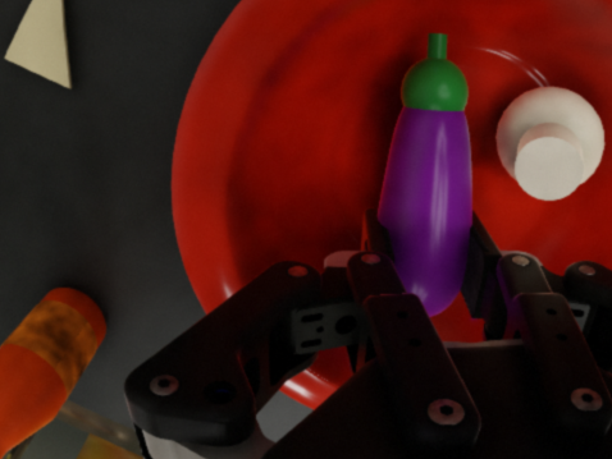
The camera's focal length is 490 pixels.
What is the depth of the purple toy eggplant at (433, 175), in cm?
15.0
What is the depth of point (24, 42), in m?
0.16
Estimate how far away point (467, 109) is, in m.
0.17
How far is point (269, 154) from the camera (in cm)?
14.6
